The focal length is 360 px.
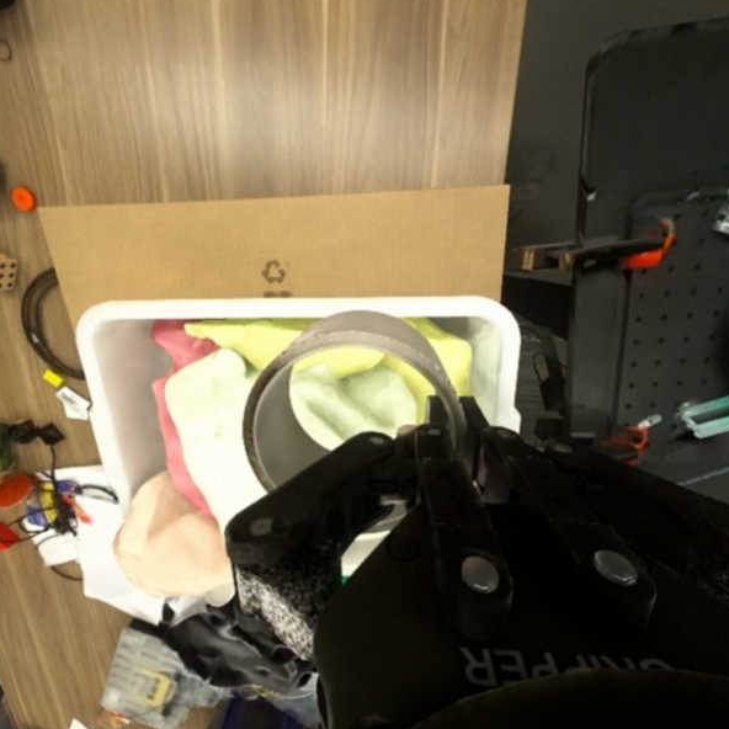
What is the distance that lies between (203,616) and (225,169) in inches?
33.50

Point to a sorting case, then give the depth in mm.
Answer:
(166, 692), 852 mm

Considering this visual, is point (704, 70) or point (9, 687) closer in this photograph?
point (704, 70)

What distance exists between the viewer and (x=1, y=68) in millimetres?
551

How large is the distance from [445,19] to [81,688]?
1.721 metres

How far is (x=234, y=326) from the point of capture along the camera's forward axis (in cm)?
30.3

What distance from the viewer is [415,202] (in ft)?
1.112

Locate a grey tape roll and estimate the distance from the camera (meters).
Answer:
[271, 455], 0.155 meters

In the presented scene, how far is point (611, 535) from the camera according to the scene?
0.235 feet

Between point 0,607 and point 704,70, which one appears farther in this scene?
point 0,607

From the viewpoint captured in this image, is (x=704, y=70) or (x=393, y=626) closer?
(x=393, y=626)

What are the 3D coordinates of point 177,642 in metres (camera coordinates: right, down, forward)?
(-0.412, 0.612, 0.804)

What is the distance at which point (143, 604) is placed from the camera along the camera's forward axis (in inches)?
31.36

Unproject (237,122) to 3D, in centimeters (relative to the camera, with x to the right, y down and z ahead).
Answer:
(-20.1, -37.9, 55.6)

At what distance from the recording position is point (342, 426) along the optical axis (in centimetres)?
29.3

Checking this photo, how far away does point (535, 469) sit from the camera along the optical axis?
0.095 meters

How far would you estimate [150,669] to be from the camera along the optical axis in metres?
0.829

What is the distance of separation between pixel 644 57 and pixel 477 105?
24.4 centimetres

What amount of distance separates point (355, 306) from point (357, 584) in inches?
8.51
